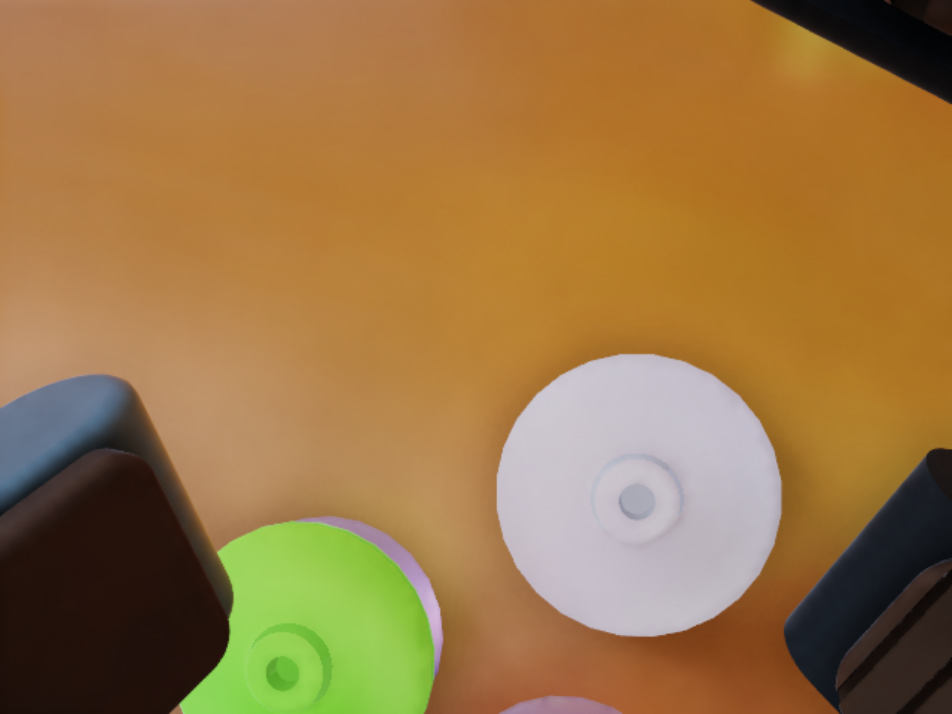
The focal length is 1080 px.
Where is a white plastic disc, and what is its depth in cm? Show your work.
Location: (686, 481)
Endpoints: (496, 495), (780, 495)
Size in the image = 780 − 496 = 284 px
True size ≈ 2.4 cm
Depth = focal length × true size / size in the image = 1080 × 2.4 / 284 = 9.1 cm
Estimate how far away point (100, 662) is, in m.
0.07
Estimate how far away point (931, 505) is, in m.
0.08
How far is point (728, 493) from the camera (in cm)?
9.1
